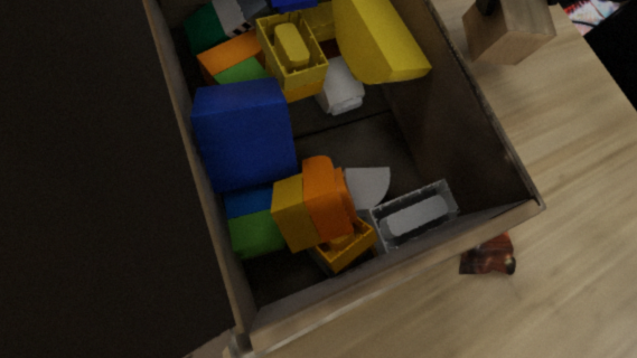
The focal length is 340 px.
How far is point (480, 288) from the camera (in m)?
0.262
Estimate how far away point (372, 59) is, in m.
0.221
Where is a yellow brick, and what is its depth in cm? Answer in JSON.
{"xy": [299, 58], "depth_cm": 22.1}
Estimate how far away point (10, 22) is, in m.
0.088
